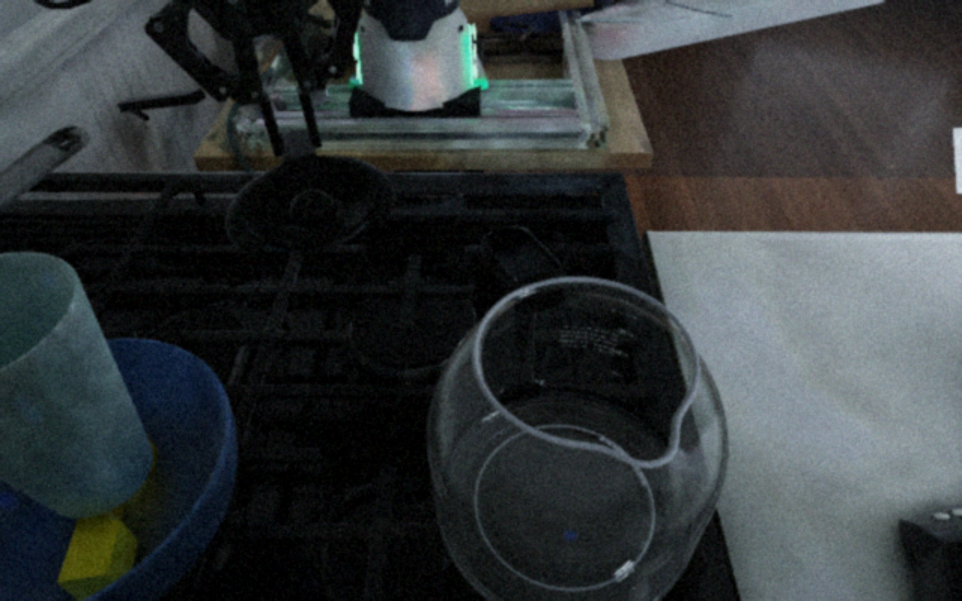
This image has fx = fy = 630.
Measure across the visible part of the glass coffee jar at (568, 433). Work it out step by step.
True span: about 13.7 cm
Endpoints: (432, 390), (724, 484)
Apparent span = sqrt((724 - 432)^2 + (484 - 390)^2) = 307 px
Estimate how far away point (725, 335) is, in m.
0.516
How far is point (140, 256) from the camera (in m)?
0.553
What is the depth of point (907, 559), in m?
0.383
